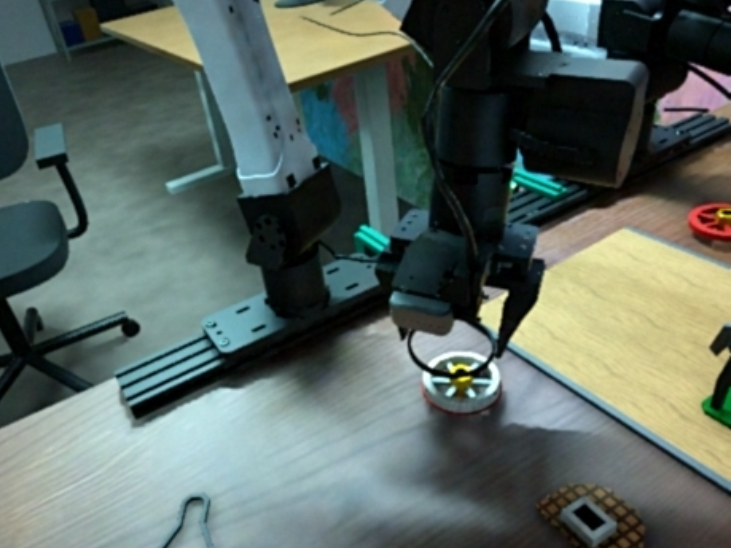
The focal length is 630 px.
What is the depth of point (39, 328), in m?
2.11
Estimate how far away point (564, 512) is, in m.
0.43
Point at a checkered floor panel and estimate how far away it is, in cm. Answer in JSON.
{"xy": [596, 507], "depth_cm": 43.2}
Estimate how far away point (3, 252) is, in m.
1.57
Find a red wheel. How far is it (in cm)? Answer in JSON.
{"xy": [723, 215], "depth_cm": 68.3}
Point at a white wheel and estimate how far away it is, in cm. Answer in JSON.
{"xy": [451, 400], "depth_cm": 52.2}
